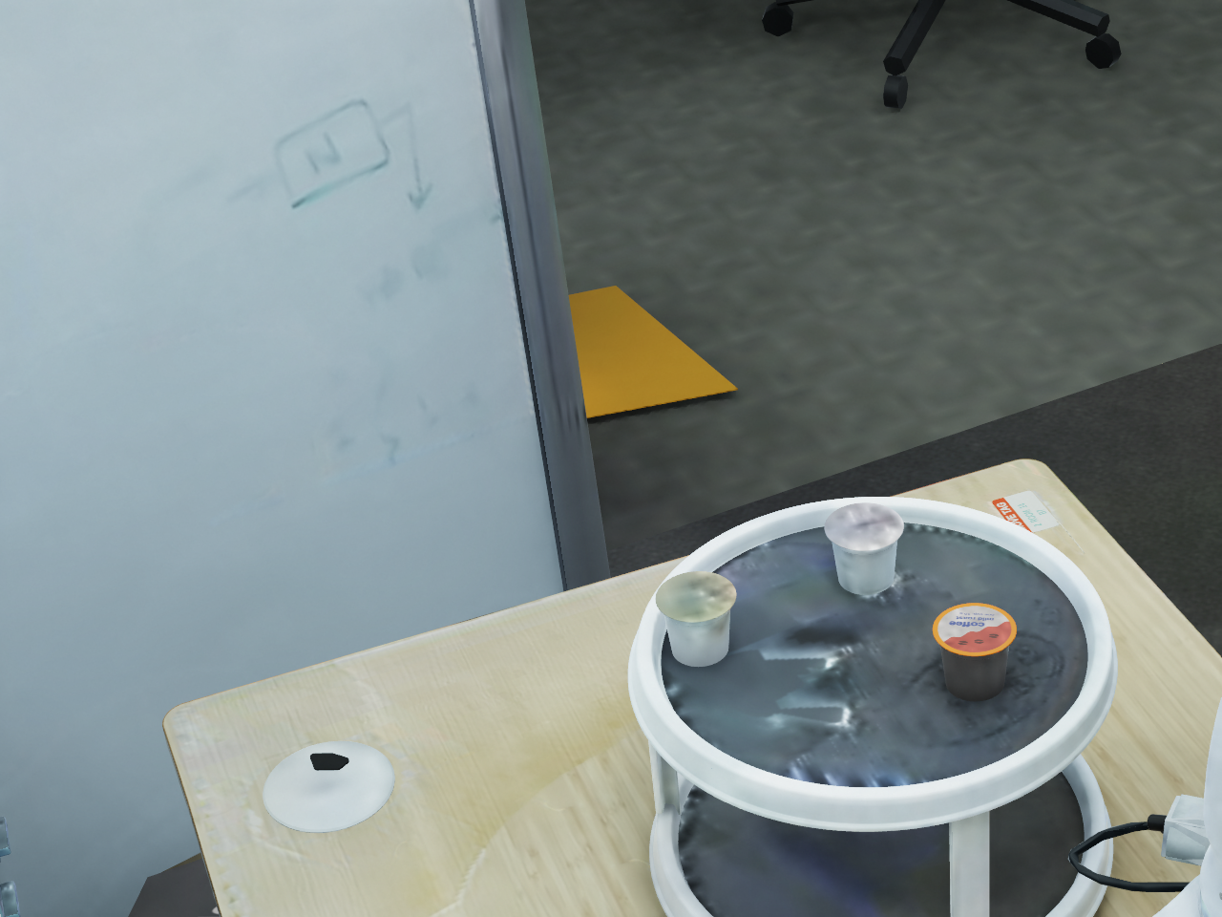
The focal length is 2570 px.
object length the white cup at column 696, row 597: 0.2 ft.
